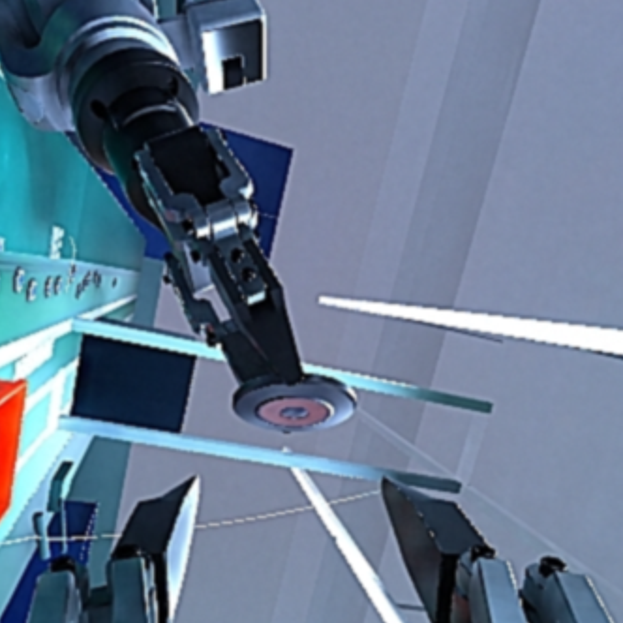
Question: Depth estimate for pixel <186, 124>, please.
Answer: 271 millimetres

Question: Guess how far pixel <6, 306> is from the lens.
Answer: 902 millimetres

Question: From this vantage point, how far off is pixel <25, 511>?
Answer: 1302 millimetres

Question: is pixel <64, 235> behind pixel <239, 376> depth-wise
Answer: yep

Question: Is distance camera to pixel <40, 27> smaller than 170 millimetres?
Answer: nope

